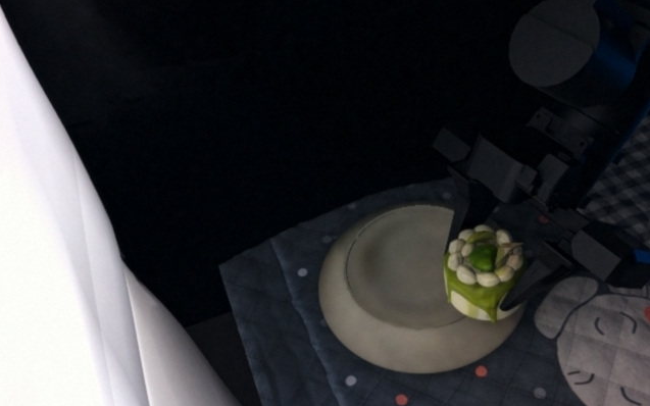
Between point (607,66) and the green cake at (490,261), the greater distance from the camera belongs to the green cake at (490,261).
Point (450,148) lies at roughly 50.8 cm from the camera.
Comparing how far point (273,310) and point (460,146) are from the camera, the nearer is point (460,146).
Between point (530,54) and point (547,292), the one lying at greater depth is point (547,292).
